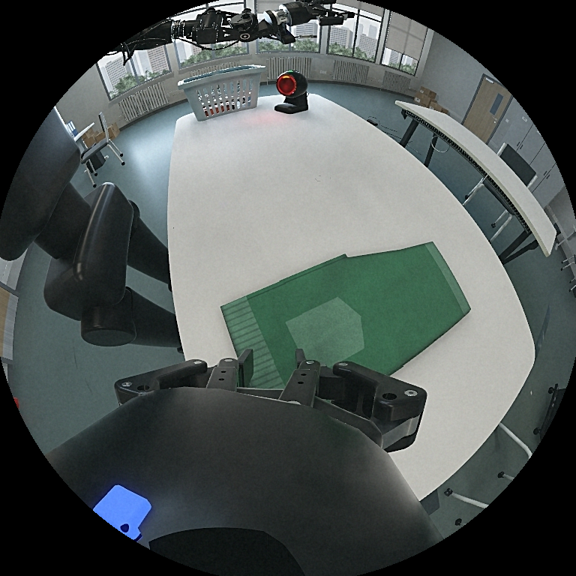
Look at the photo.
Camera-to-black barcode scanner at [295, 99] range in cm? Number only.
44.3
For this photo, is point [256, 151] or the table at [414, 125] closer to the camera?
point [256, 151]
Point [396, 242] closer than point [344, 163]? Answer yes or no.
yes
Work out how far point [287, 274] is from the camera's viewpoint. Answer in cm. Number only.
24.9
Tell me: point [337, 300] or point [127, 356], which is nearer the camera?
point [337, 300]
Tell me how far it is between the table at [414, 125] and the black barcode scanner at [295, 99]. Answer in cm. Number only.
84.6
